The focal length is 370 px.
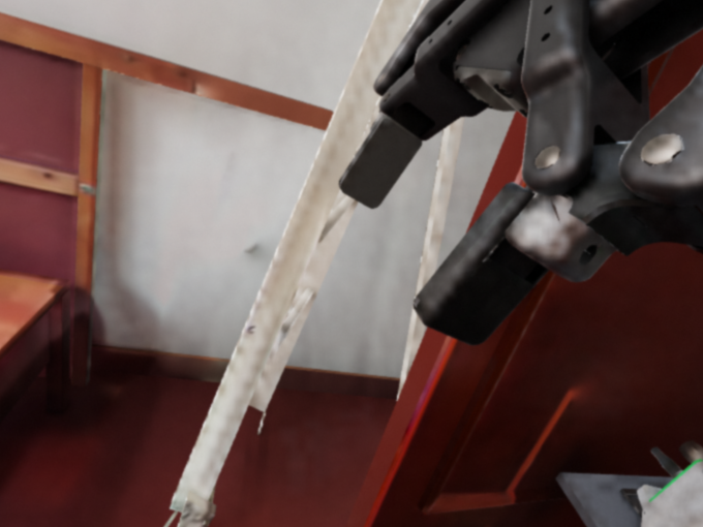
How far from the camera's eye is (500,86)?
9.9cm

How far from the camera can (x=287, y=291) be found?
2.184 feet

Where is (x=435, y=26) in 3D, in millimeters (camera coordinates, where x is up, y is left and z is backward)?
(103, -37, -151)

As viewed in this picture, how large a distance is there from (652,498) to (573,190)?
52.4 centimetres

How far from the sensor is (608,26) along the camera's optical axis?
0.253 ft

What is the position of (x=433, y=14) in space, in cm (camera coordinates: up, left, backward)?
(10.5, -3.5, -14.7)

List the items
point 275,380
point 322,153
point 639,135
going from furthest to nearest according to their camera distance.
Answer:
point 275,380 > point 322,153 > point 639,135

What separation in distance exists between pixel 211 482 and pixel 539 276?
0.957 metres

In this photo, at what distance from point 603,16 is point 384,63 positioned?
0.509 meters

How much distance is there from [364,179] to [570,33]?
0.325ft

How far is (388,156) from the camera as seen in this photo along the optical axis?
159 millimetres

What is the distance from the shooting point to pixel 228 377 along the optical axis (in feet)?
2.392

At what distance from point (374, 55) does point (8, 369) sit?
0.995 metres

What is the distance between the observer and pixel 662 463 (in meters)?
0.449

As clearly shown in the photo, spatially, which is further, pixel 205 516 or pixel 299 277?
pixel 205 516

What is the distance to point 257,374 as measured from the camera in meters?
0.736

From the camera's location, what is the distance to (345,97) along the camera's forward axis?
1.785ft

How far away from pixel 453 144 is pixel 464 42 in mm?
503

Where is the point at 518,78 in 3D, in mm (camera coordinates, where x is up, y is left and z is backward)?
(49, -44, -93)

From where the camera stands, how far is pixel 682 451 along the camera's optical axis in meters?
0.463

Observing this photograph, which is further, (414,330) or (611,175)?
(414,330)

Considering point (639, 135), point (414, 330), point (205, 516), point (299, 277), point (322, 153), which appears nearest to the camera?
point (639, 135)
